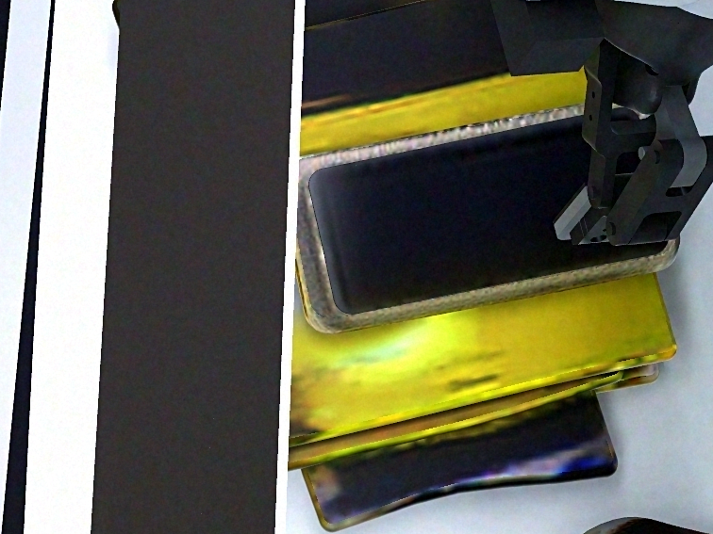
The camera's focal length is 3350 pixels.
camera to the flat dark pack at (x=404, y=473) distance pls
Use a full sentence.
Along the camera's viewing axis, the flat dark pack at (x=404, y=473) is 135 cm out.
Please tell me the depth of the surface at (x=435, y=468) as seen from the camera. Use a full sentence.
The camera sees the surface at (x=435, y=468) at a depth of 135 cm.
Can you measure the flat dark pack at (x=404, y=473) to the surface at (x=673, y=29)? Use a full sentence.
A straight line from the flat dark pack at (x=404, y=473) to the surface at (x=673, y=29) would be 28 cm long.
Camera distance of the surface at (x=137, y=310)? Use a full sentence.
The estimated depth of the surface at (x=137, y=310) from the camera is 75 cm.
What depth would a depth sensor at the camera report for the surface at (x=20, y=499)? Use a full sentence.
In this image, the depth of the surface at (x=20, y=499) is roughly 137 cm.
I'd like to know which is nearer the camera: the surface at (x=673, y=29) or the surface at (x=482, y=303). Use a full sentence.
Of the two, the surface at (x=673, y=29) and the surface at (x=482, y=303), the one nearest the camera is the surface at (x=673, y=29).
